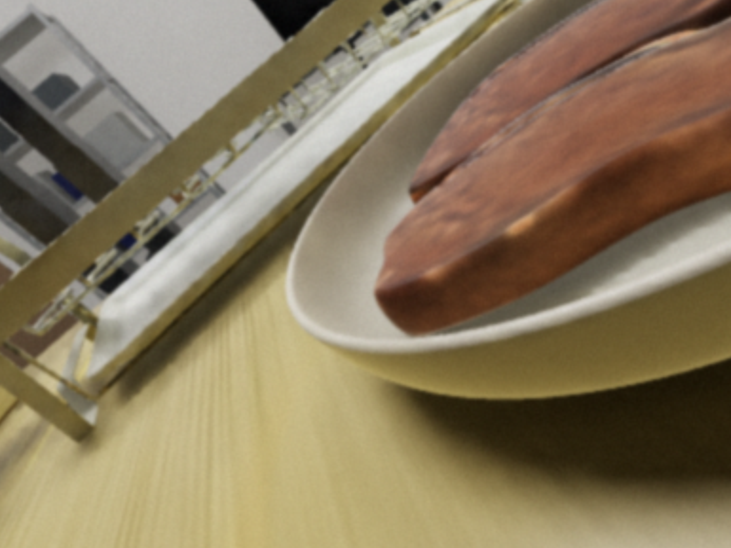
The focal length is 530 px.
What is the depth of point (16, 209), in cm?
75.4
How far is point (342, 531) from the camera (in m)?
0.121
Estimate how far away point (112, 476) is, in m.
0.231
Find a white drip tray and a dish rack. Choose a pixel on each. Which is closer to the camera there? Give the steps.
White drip tray: at (431, 46), depth: about 45.9 cm
Dish rack: at (251, 95), depth: about 29.9 cm
Comparison: 29.9 < 45.9
Answer: dish rack
